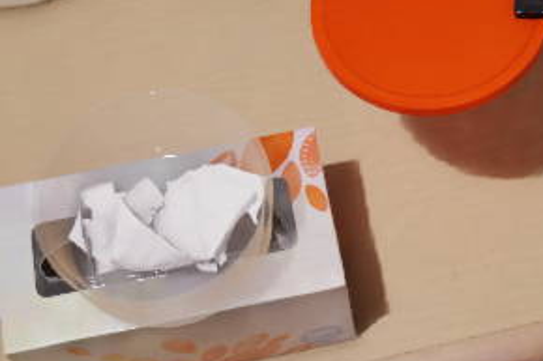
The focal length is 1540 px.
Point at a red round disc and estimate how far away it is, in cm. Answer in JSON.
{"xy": [396, 30], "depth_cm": 98.7}
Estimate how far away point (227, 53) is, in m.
1.231
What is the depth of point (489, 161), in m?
1.193
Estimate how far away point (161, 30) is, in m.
1.239
